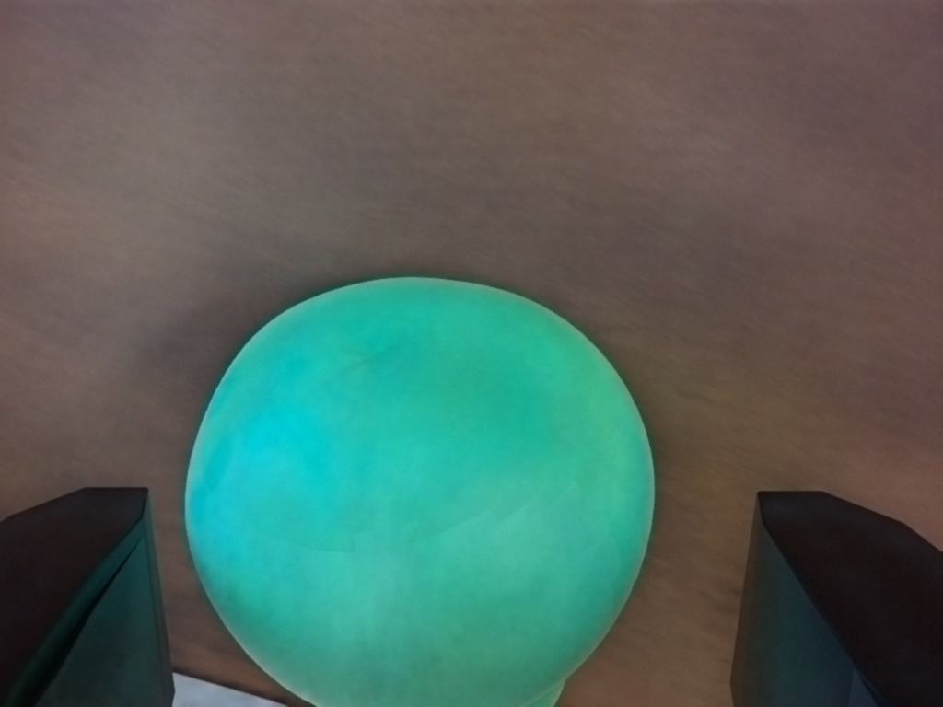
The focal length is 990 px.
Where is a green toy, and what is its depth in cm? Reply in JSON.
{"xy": [332, 498], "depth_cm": 7.2}
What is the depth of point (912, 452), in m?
0.113
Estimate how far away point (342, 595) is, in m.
0.072
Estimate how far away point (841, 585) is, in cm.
7.3
